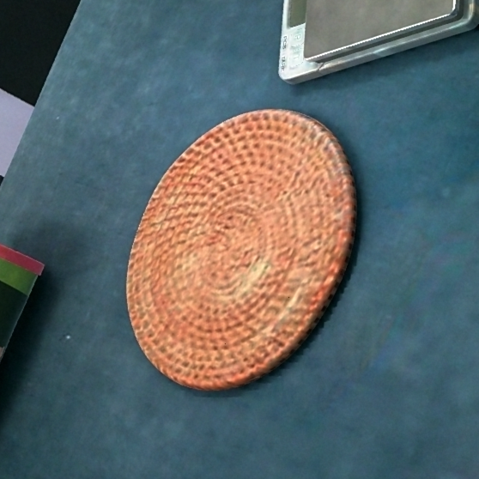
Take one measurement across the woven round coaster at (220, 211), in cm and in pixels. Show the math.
Real size ≈ 15.9 cm
Edge pixels: (175, 381), (307, 116)
Apparent size = √((307 − 175)² + (381 − 116)²) = 296 px
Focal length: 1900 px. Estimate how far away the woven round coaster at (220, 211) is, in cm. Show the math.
Distance from the camera = focal length × real size / apparent size = 1900 × 15.9 / 296 = 102.1 cm
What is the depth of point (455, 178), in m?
0.946
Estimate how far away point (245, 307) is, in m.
1.005
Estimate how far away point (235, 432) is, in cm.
98.9
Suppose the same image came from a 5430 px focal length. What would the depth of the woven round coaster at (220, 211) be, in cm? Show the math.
Distance from the camera = focal length × real size / apparent size = 5430 × 15.9 / 296 = 291.7 cm
